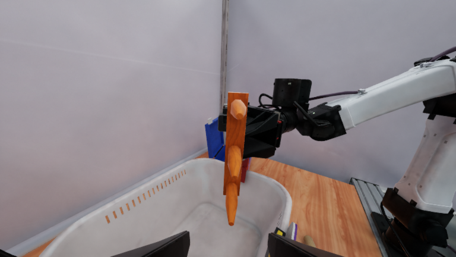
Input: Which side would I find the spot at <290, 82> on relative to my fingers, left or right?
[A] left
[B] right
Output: [B]
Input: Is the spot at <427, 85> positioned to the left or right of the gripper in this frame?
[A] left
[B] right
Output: [B]
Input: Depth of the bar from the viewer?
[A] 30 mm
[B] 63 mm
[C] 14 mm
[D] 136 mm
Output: [D]
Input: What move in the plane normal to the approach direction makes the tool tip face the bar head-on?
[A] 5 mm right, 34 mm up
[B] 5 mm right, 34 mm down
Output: [A]
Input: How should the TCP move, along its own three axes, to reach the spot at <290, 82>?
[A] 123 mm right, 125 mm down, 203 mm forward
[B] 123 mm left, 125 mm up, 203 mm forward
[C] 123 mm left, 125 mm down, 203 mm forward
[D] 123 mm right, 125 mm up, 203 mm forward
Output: [D]
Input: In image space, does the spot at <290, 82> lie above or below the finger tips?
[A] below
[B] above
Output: [B]
